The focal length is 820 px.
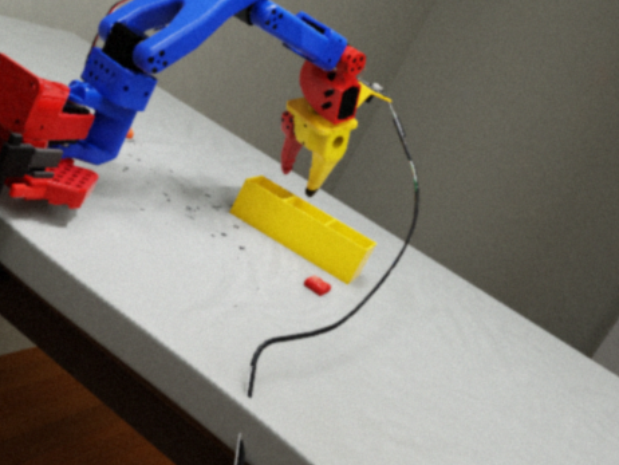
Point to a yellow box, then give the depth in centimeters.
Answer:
[319,247], 81.5 centimeters

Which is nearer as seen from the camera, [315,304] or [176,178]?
[315,304]

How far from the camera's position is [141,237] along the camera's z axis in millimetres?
660

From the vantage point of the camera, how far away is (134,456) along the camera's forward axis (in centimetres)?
167.3

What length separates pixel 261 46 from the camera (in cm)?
200.3

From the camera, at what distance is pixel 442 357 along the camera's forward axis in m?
0.758

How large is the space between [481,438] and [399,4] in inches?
84.15

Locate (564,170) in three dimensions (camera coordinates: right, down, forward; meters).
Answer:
(0.823, -0.199, 2.689)

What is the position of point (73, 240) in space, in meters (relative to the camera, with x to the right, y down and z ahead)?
(-0.173, 0.006, 0.590)

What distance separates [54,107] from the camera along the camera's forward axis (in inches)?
22.50

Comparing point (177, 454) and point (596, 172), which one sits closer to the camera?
point (177, 454)

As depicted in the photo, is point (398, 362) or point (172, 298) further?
point (398, 362)

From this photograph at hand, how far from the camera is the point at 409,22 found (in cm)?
272.3

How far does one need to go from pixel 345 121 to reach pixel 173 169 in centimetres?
19.7

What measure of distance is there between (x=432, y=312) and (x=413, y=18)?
2040 millimetres

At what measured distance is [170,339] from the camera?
0.528 m

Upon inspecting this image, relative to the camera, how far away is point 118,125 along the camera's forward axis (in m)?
0.643

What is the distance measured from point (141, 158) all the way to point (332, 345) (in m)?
0.330
